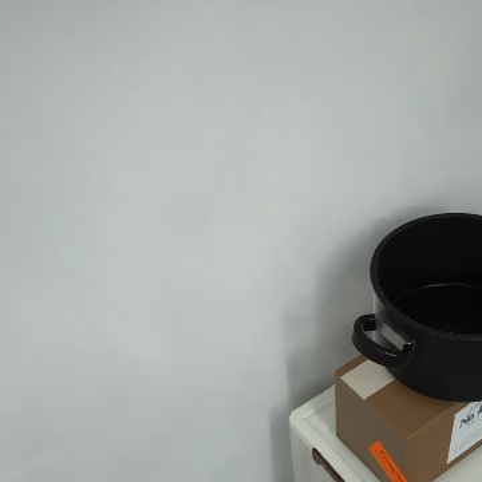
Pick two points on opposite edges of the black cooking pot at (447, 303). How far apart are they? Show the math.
True span ≈ 26.8 cm
Edge pixels: (430, 397), (480, 215)
Span in pixels = √((480 - 430)² + (397 - 215)²) = 189 px
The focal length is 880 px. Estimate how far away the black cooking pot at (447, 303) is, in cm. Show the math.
Depth = focal length × true span / span in pixels = 880 × 26.8 / 189 = 124.8 cm
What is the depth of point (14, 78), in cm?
88.8
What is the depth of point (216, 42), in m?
0.991
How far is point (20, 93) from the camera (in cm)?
90.0
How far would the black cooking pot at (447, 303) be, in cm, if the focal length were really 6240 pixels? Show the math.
Depth = focal length × true span / span in pixels = 6240 × 26.8 / 189 = 884.8 cm
